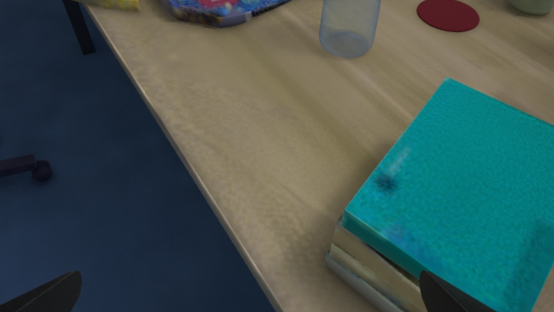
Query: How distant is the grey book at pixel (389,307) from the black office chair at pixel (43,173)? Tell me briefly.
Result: That's roughly 124.1 cm.
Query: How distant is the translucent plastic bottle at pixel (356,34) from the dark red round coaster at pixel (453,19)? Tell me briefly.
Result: That's roughly 19.5 cm.
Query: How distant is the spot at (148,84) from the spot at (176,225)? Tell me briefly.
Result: That's roughly 77.2 cm.
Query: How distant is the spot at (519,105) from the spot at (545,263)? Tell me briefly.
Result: That's roughly 28.9 cm.
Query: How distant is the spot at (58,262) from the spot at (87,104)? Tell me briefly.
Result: That's roughly 62.5 cm.
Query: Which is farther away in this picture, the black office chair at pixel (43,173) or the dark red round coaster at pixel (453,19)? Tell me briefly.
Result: I'd go with the black office chair.
